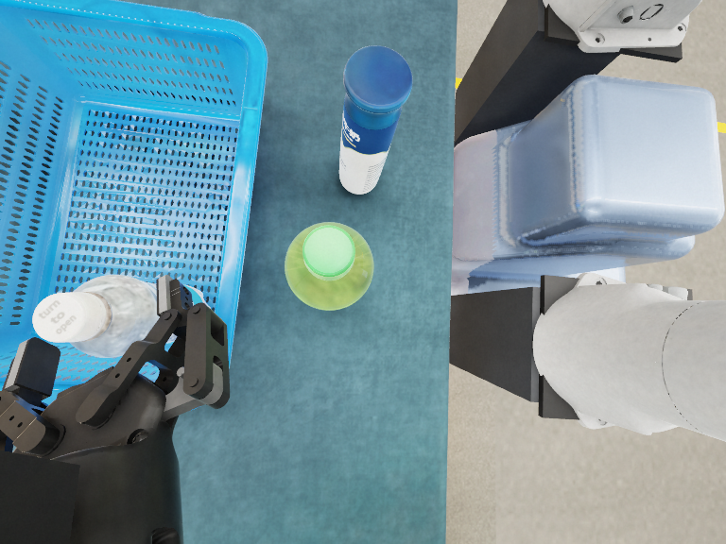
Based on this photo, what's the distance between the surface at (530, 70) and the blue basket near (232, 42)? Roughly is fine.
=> approx. 46 cm
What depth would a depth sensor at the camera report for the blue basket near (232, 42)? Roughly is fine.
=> approx. 30 cm
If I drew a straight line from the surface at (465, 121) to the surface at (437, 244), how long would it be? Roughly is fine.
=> approx. 43 cm
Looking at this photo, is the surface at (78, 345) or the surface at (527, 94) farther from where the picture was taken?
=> the surface at (527, 94)
